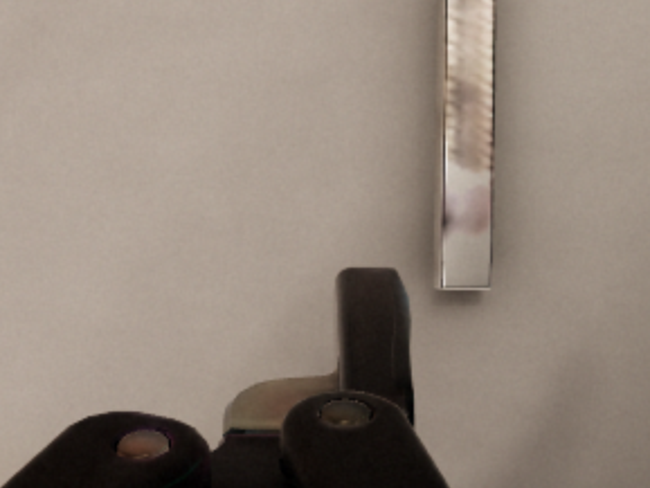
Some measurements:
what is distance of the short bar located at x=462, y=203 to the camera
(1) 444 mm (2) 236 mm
2
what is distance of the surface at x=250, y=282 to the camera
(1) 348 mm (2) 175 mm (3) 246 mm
3
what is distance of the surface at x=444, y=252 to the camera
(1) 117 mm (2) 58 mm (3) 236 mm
3
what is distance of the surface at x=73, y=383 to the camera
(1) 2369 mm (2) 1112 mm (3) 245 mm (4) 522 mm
3
